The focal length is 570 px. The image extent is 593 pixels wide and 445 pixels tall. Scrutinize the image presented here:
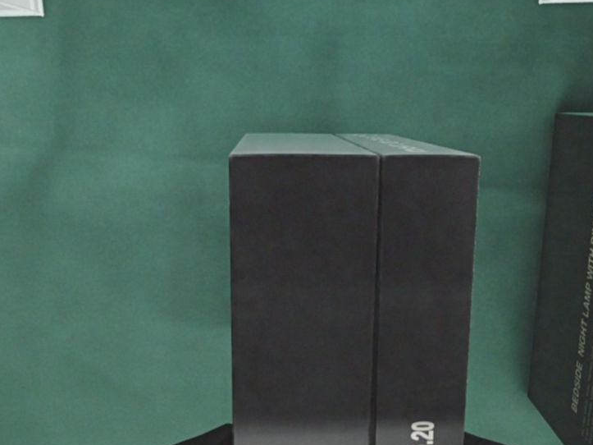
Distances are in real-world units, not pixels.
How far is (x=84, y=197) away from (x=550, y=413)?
0.776ft

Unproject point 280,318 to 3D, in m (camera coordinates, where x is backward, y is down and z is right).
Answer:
(-0.120, 0.020, -0.003)

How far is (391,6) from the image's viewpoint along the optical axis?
24.8 cm

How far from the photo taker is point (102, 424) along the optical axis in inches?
11.53

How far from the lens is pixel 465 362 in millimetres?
124

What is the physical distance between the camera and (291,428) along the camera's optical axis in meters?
0.125

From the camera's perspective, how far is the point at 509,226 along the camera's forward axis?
0.883 ft

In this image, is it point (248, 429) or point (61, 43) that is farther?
point (61, 43)

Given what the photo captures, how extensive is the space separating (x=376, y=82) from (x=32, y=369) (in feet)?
0.713

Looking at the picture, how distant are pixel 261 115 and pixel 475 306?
138 millimetres

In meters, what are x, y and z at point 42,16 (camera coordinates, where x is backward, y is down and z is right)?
(-0.249, -0.089, -0.111)

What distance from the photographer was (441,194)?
11.6cm

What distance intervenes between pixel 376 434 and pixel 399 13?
7.33 inches

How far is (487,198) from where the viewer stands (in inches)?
10.48

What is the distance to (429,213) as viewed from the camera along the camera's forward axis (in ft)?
0.383

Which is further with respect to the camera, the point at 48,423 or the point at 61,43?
the point at 48,423
